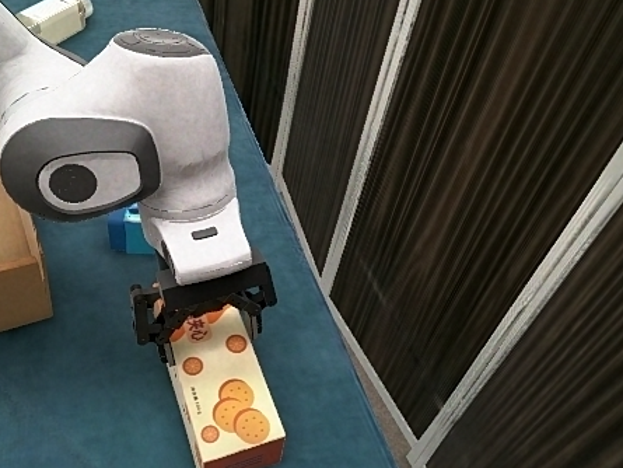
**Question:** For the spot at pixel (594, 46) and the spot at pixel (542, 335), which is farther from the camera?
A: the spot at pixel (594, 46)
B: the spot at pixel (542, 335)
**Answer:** B

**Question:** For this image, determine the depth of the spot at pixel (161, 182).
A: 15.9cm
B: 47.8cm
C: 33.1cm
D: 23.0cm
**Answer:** B

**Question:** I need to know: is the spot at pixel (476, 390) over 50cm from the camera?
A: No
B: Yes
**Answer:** B

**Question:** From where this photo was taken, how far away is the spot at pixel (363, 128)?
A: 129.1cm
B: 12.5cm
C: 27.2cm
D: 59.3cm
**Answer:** A

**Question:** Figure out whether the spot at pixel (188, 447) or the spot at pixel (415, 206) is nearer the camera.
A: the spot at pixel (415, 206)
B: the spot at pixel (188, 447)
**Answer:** B

